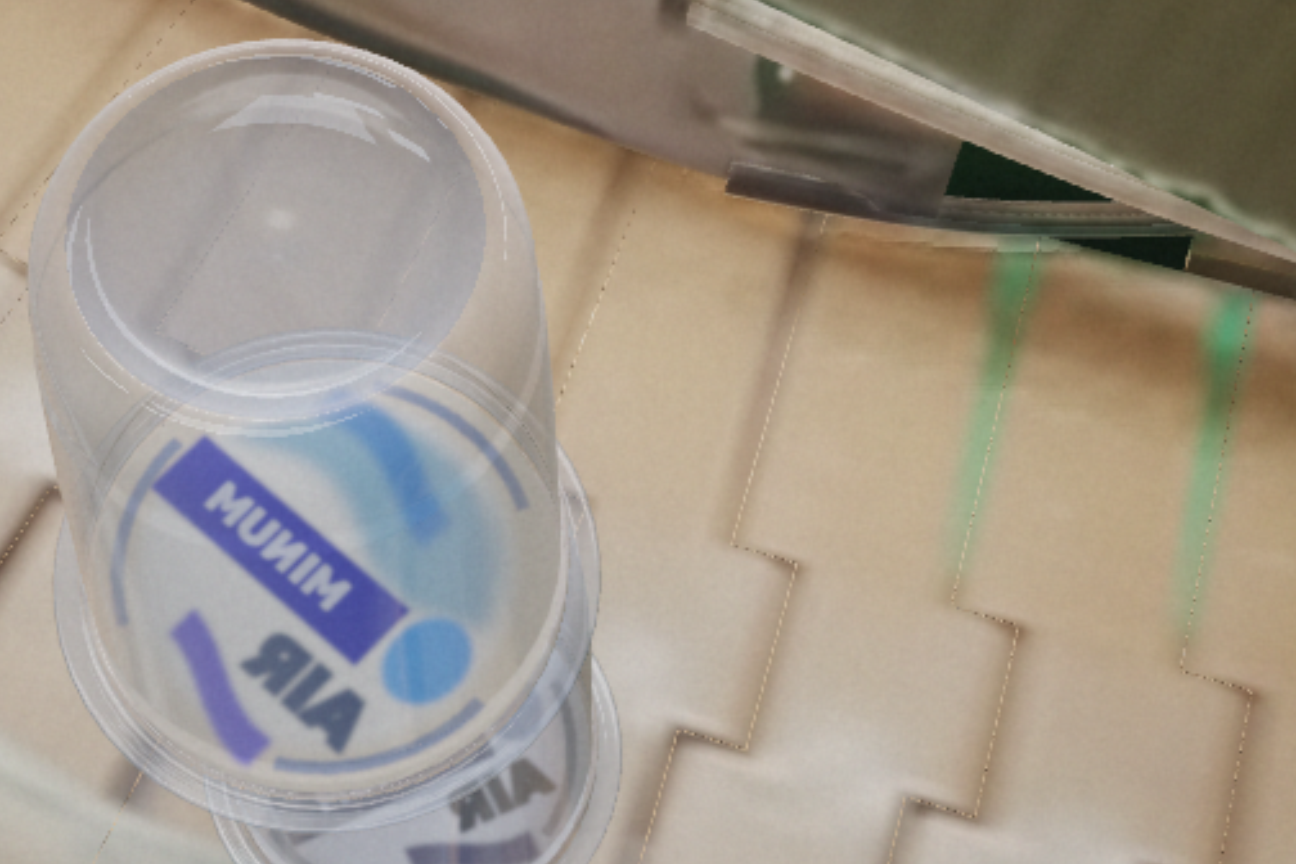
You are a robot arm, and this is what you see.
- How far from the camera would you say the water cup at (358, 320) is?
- 162 millimeters
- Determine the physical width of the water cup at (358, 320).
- 48 millimeters
